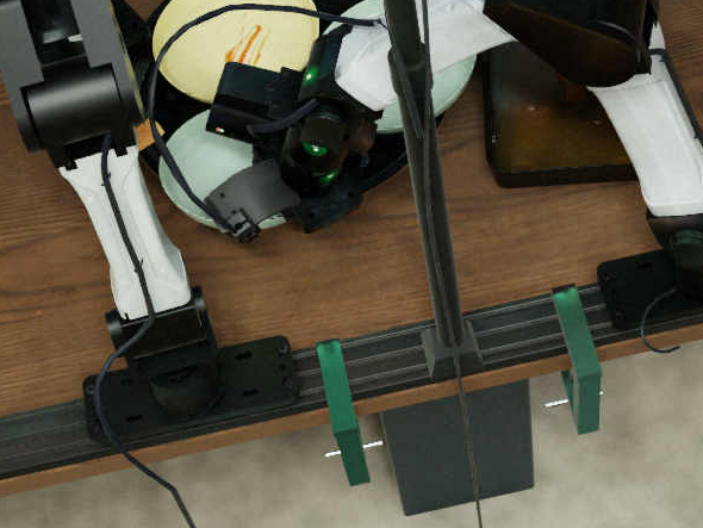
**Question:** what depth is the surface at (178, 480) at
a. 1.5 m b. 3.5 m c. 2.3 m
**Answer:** c. 2.3 m

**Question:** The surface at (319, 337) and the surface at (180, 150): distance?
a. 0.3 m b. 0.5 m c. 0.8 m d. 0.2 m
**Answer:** a. 0.3 m

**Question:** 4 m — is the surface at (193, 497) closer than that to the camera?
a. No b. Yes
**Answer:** b. Yes

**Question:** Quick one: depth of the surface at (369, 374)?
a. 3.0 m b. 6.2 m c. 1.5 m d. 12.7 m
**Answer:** c. 1.5 m

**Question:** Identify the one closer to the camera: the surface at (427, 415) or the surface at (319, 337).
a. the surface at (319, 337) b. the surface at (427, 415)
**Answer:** a. the surface at (319, 337)

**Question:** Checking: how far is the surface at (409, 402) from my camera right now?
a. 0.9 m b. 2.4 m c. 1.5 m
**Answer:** c. 1.5 m

